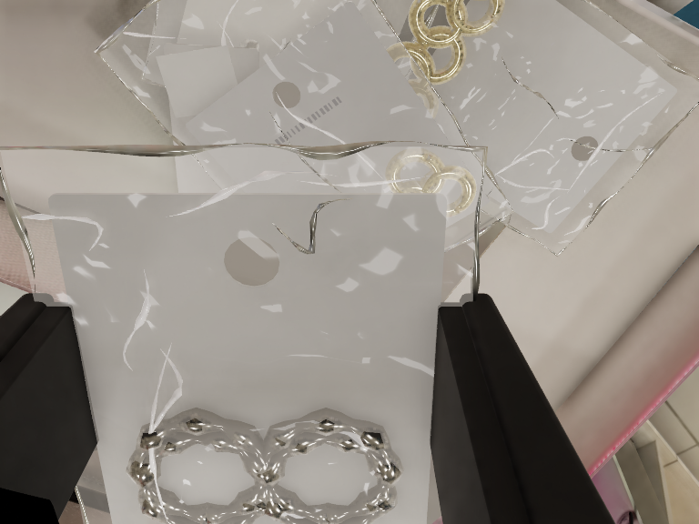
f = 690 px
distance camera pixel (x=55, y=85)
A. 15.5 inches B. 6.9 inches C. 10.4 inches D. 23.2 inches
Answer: B
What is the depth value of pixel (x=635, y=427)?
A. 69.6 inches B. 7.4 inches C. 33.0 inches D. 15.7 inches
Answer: B
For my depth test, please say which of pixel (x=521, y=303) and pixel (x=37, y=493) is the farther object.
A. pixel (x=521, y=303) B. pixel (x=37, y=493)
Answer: A
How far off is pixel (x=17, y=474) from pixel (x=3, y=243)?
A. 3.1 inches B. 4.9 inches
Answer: B
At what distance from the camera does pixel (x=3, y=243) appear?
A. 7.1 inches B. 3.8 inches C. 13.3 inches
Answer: A
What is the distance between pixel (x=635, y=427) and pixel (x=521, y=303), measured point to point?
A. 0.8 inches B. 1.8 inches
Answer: B
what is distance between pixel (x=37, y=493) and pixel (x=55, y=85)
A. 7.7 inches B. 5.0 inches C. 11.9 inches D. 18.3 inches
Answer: B
